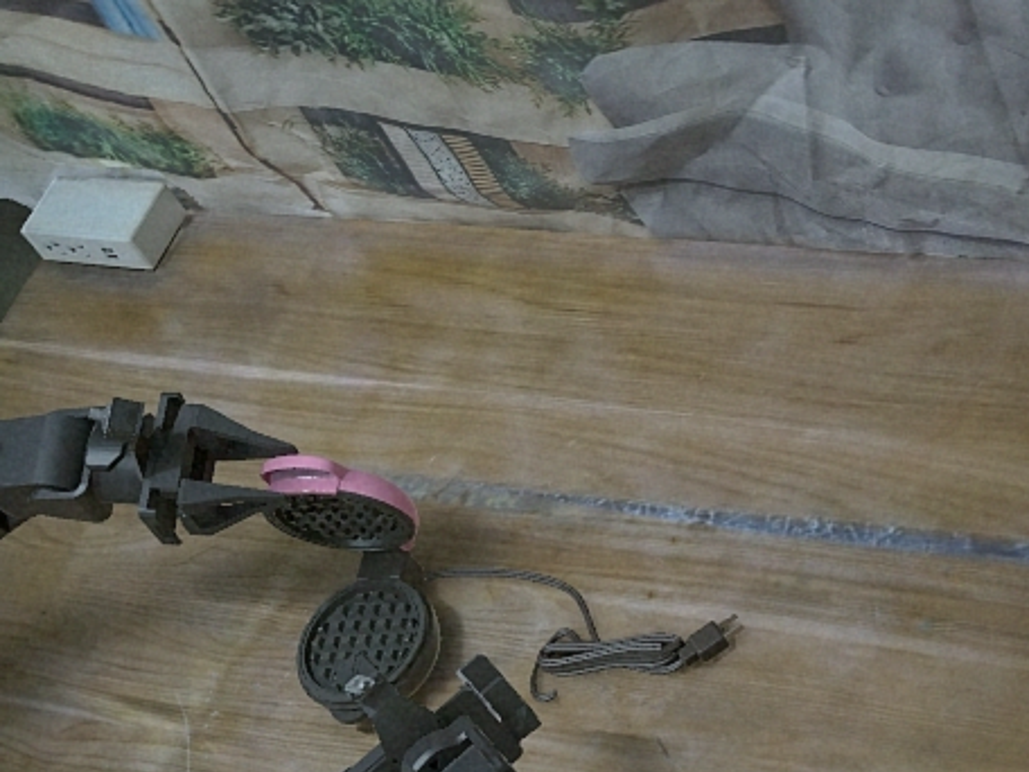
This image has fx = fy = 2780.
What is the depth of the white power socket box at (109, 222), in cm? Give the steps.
Actual size ≈ 15.0 cm
Edges: (29, 215), (180, 229)
Apparent size = √((180 − 29)² + (229 − 215)²) = 152 px
Distance = focal length × actual size / apparent size = 2780 × 15.0 / 152 = 274.3 cm
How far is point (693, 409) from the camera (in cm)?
222.4
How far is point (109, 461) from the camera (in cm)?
206.8
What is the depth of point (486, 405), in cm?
231.7
